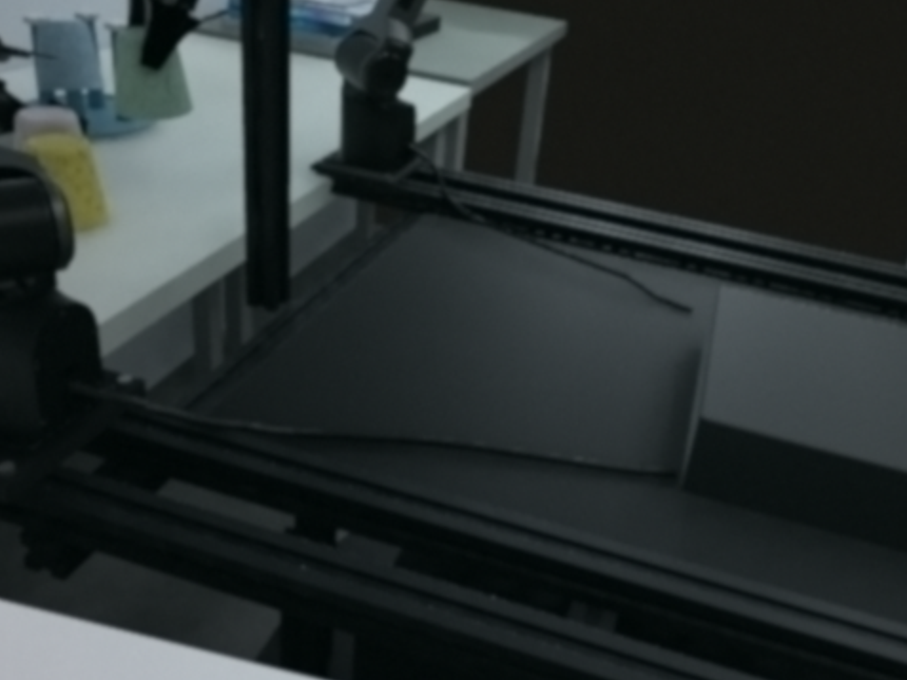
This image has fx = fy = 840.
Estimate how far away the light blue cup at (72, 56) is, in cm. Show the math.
Real size ≈ 8.3 cm
Edge pixels: (72, 21), (72, 89)
Apparent size = 89 − 21 = 68 px
Distance from the camera = focal length × real size ÷ apparent size = 840 × 8.3 ÷ 68 = 102.5 cm
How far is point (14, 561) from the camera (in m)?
1.377
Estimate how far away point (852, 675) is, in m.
0.498
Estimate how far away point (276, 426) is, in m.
0.637
